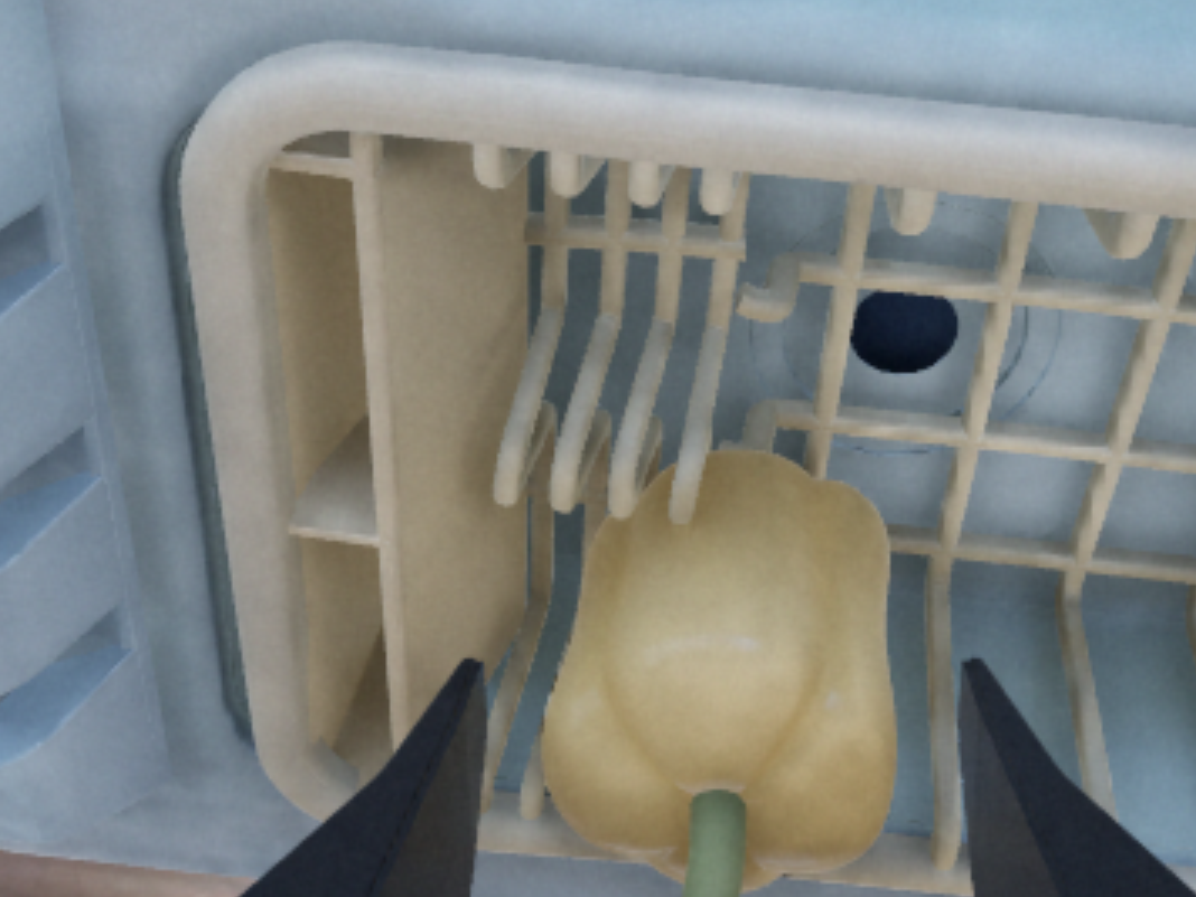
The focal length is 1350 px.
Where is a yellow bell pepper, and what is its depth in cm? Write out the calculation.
Pixel: (781, 656)
Edges: (550, 702), (892, 702)
Size in the image = 892 - 550 = 342 px
Real size ≈ 4.6 cm
Distance = focal length × real size / size in the image = 1350 × 4.6 / 342 = 18.2 cm
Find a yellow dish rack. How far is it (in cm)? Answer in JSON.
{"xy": [388, 421], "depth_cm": 16.8}
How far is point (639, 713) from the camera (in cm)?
17.2
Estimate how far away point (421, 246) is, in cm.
16.5
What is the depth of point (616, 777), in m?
0.176
